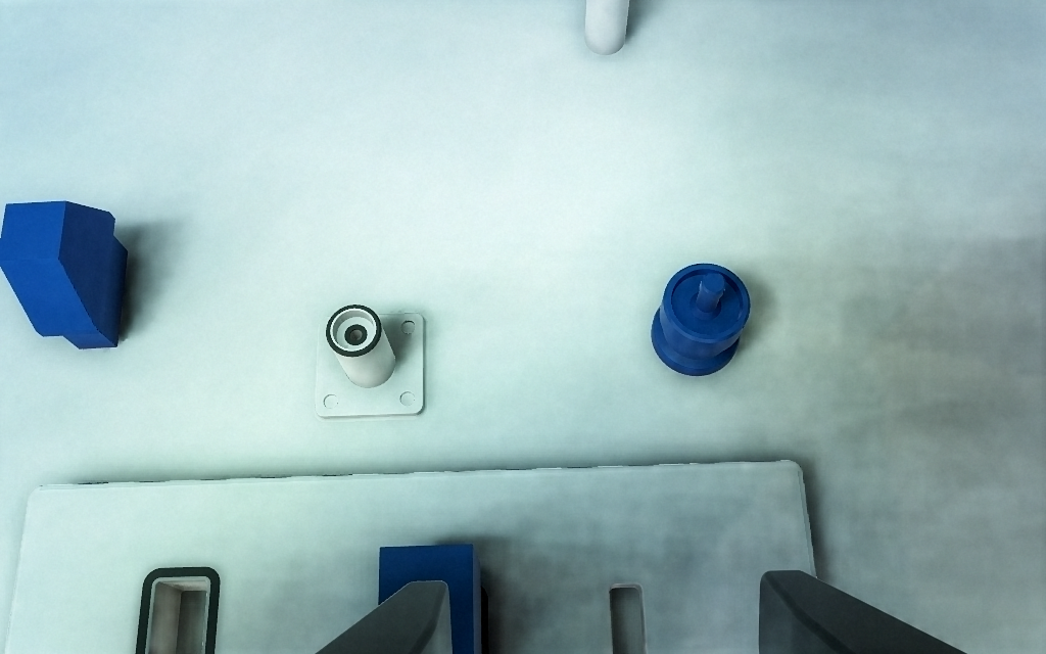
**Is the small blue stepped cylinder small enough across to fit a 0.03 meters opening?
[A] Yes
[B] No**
A

